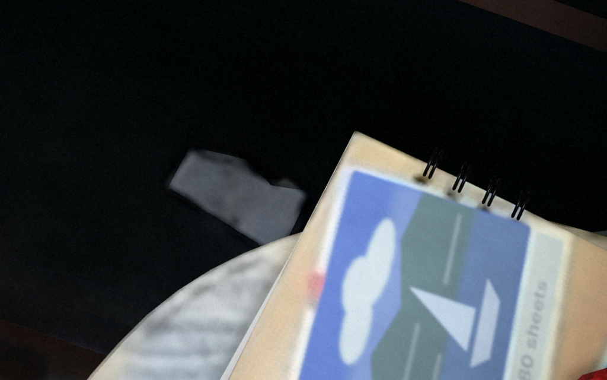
At what distance from the camera does the grey paper scrap seen at (x=237, y=203) appear?
1.182 meters
Looking at this photo, what's the depth of point (x=544, y=28)?
1.586 meters
What is the range offset of point (x=224, y=246) behind point (x=160, y=364)?
0.570 meters
Give the depth of point (x=152, y=244) relative to the camera.
1.158 meters
